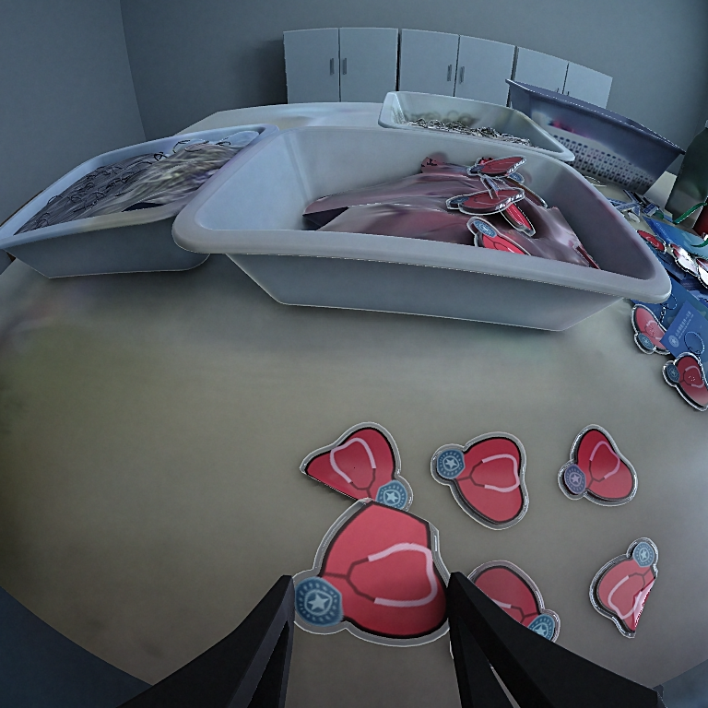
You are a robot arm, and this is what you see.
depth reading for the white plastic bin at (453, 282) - 7.8 inches
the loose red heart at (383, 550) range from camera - 4.1 inches
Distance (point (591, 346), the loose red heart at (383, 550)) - 9.2 inches
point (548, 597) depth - 5.0 inches
